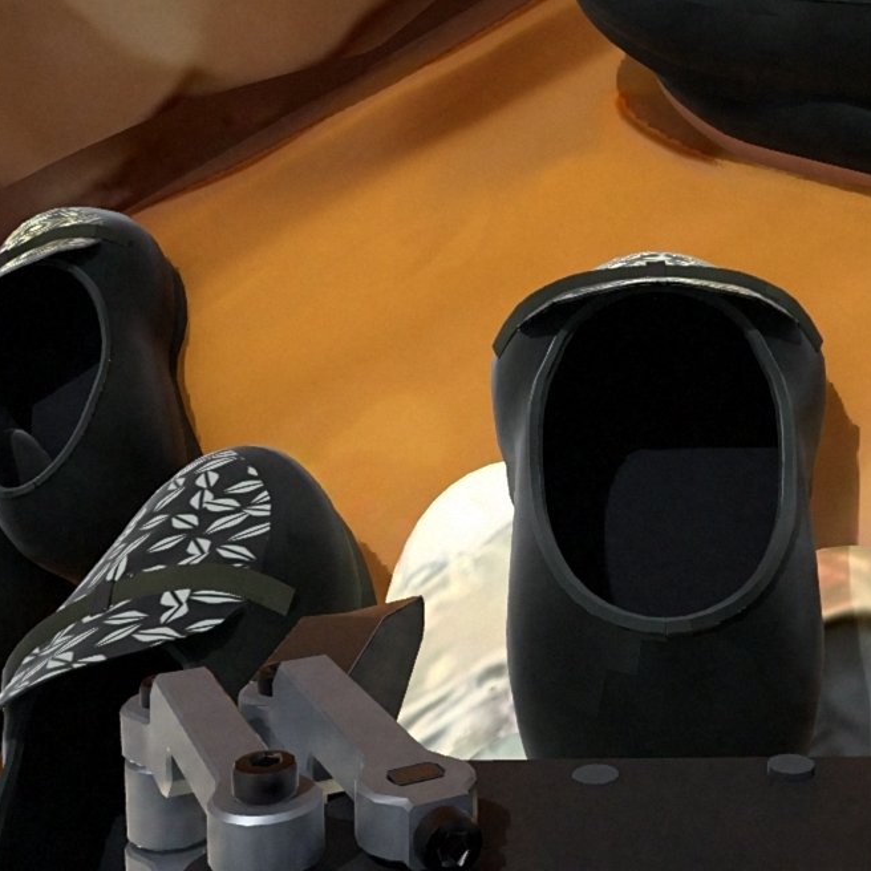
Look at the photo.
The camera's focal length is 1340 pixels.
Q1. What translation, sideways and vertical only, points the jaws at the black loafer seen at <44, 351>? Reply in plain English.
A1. 25.3 centimetres left and 0.7 centimetres up to line up with the black loafer seen at <44, 351>.

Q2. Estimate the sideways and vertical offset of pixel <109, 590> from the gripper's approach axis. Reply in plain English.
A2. To line the gripper up with pixel <109, 590> in its own frame, it should move 13.0 centimetres left and 2.1 centimetres down.

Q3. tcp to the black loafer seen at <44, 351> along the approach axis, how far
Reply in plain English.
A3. Still 31.4 centimetres.

